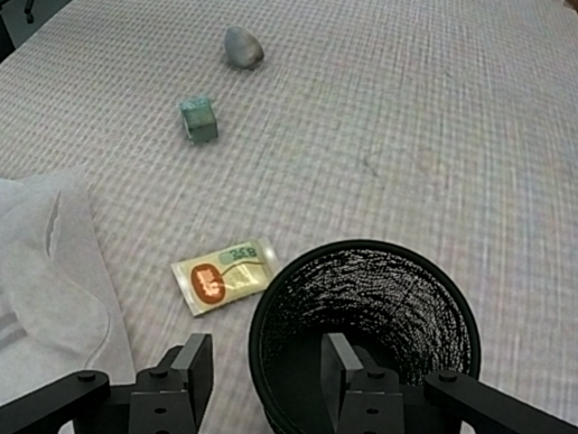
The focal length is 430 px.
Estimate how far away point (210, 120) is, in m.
0.32
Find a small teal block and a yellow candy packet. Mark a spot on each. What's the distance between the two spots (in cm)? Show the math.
Small teal block: at (199, 126), depth ≈ 32.2 cm
Yellow candy packet: at (205, 274), depth ≈ 26.2 cm
Difference across the image ≈ 10.6 cm
Depth difference = 32.2 - 26.2 = 6.0 cm
Straight-line distance = sqrt(difference across the image^2 + depth difference^2) = sqrt(10.6^2 + 6.0^2) = 12.2 cm
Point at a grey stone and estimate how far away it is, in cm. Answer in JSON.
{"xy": [240, 48], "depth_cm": 37.1}
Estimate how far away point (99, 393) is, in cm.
9.4
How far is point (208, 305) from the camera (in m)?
0.26
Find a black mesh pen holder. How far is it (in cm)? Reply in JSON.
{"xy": [298, 387], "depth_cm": 22.8}
